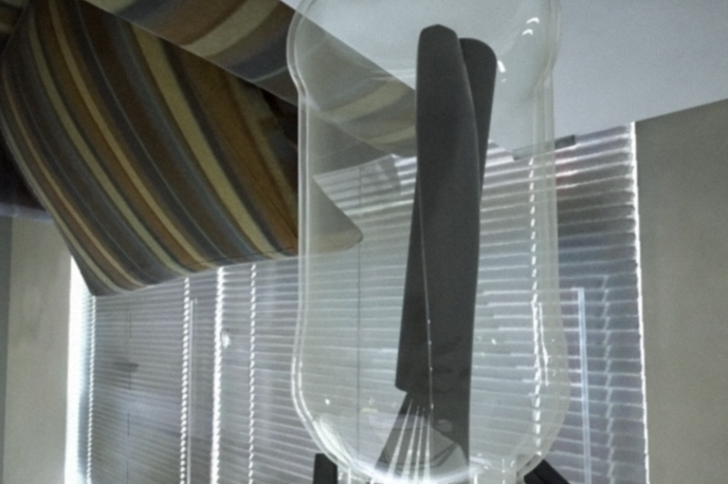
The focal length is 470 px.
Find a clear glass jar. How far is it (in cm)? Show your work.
Pixel: (430, 129)
Edges: (298, 279), (558, 277)
Size in pixels = sqrt((558 - 298)^2 + (279 - 277)^2) = 260 px
Real size: about 7.1 cm
Depth = focal length * real size / size in pixels = 470 * 7.1 / 260 = 12.8 cm
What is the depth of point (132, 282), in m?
0.729
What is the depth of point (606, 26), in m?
0.224
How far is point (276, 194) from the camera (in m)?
0.452
